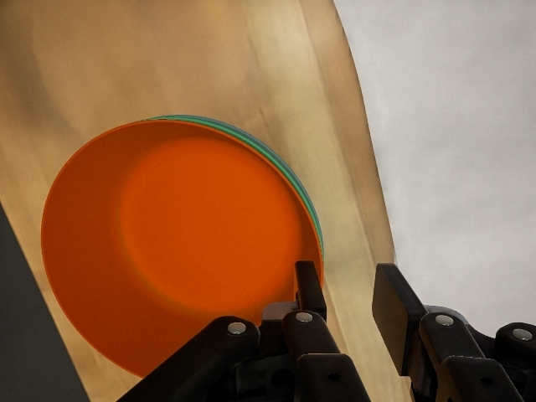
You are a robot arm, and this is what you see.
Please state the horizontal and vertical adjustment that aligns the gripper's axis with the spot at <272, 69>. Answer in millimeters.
left: 25 / up: 78
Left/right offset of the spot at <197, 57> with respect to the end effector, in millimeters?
left: 63
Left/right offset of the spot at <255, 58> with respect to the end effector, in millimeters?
left: 34
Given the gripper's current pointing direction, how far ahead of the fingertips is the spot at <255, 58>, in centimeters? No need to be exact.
8
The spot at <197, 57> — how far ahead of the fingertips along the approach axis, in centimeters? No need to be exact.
8
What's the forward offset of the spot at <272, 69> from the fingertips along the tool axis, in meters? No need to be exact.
0.08
